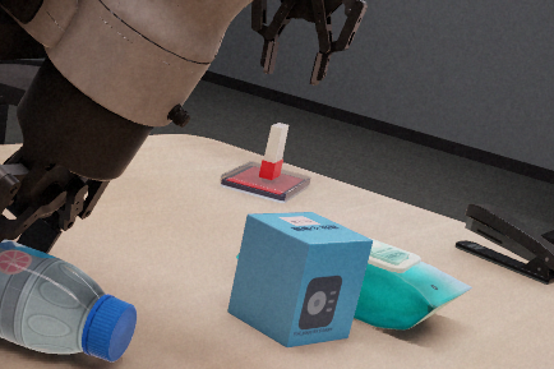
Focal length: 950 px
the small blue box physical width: 9.7 cm
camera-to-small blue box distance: 70.2 cm
